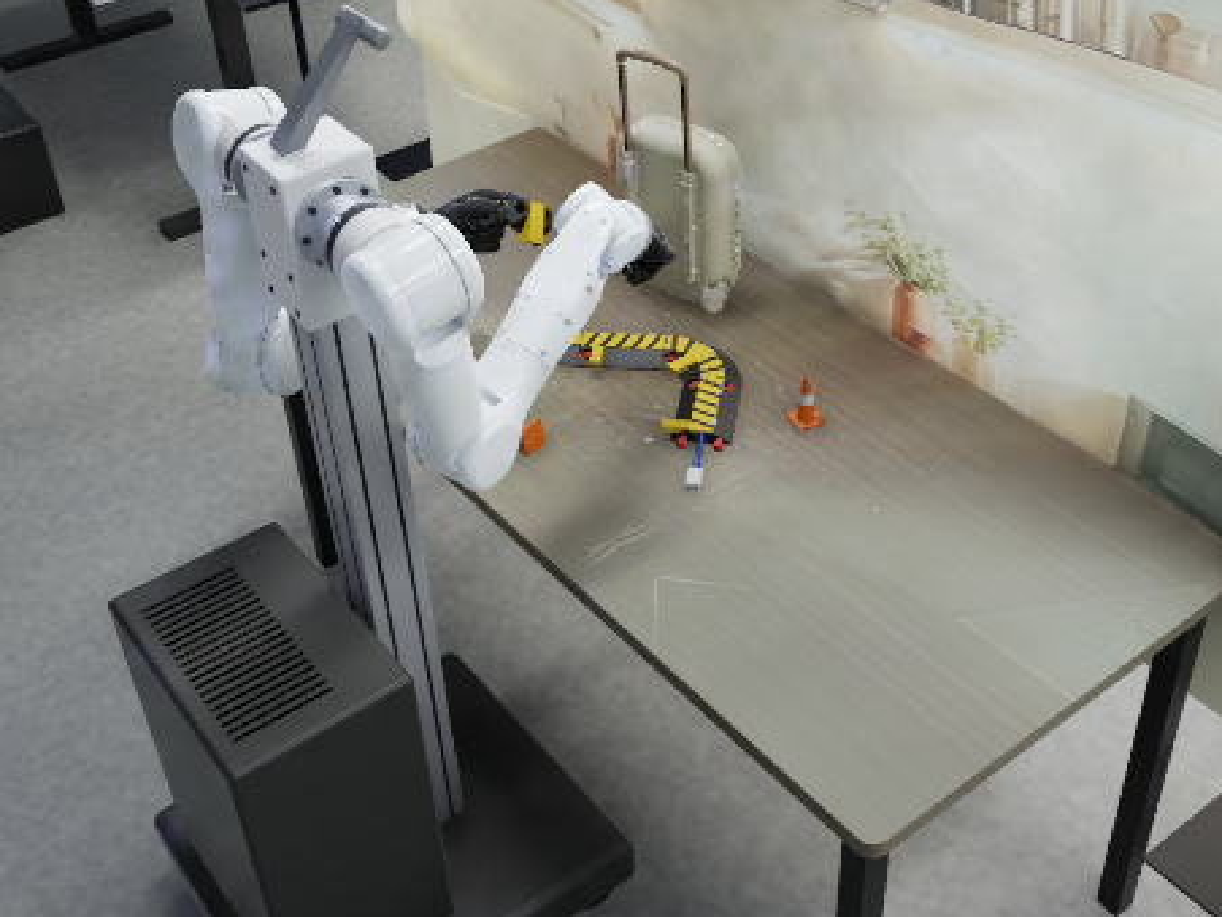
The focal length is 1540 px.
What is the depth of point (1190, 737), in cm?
264.6
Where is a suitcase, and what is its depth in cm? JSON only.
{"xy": [701, 231], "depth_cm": 235.8}
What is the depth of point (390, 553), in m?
2.068
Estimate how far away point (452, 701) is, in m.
2.615
